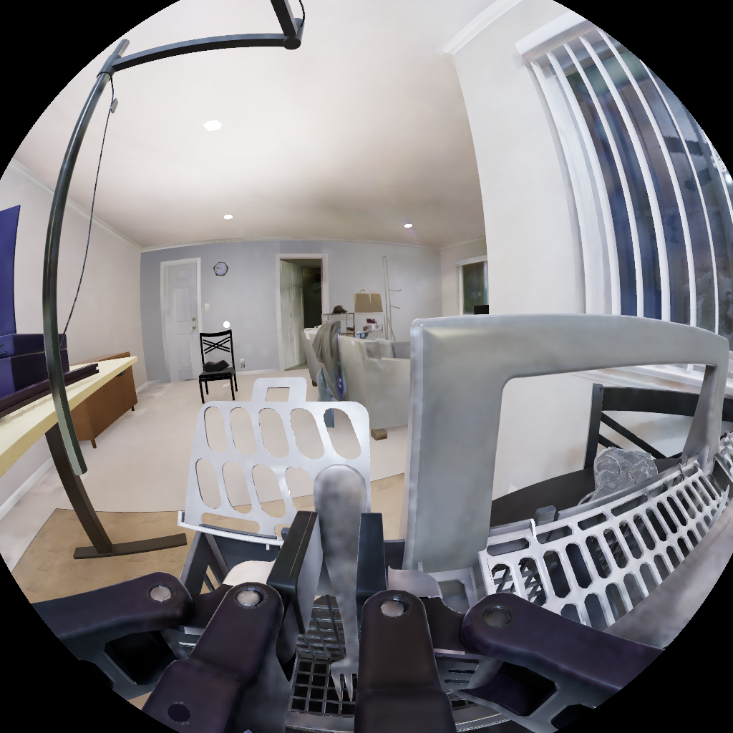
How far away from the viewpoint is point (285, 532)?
0.10m

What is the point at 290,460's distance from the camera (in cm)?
11.7

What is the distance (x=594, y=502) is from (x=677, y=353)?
92 millimetres

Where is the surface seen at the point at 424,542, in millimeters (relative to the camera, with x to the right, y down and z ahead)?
(22, 67, 92)

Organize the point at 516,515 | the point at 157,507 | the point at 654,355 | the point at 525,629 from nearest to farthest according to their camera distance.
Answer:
the point at 525,629 < the point at 654,355 < the point at 516,515 < the point at 157,507

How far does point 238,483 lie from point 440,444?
1.79m

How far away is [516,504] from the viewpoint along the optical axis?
0.31m

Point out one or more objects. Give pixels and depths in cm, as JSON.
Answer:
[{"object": "chair", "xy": [611, 401], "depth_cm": 41.4}]

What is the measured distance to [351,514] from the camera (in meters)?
0.08

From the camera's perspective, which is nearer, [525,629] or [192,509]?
[525,629]

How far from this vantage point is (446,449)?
9.2 cm

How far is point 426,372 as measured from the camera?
88 millimetres

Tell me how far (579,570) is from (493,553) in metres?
0.05

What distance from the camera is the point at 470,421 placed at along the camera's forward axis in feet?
0.30

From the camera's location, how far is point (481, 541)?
9.2 cm

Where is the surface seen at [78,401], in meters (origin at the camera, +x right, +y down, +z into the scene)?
(-0.540, 0.065, 0.332)

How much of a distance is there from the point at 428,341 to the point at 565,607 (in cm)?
16.0
